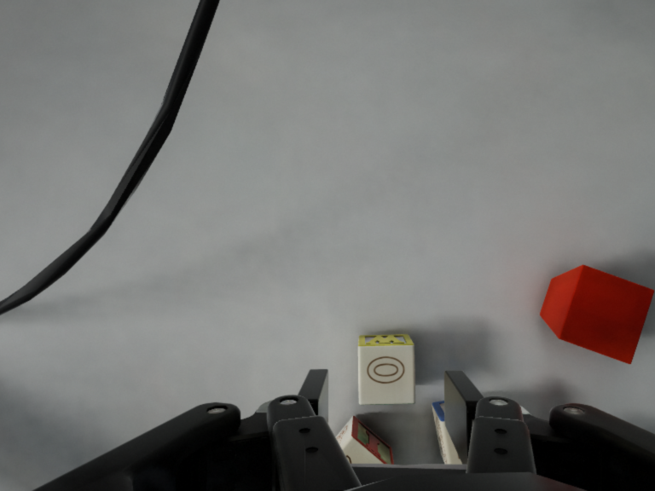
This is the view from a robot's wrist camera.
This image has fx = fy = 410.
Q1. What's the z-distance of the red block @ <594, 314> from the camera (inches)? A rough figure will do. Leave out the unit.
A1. 8

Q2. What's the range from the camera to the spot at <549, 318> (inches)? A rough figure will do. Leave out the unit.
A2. 9

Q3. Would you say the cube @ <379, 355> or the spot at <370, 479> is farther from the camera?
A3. cube @ <379, 355>

